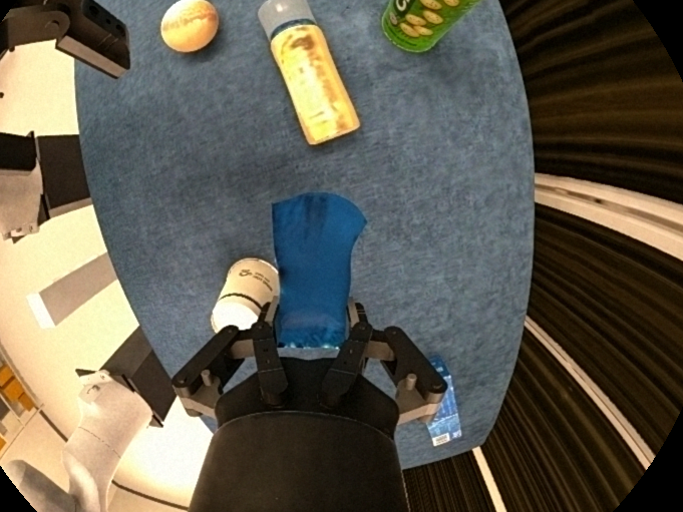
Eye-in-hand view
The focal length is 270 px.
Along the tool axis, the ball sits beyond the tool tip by 62mm.
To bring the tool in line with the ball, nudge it left.
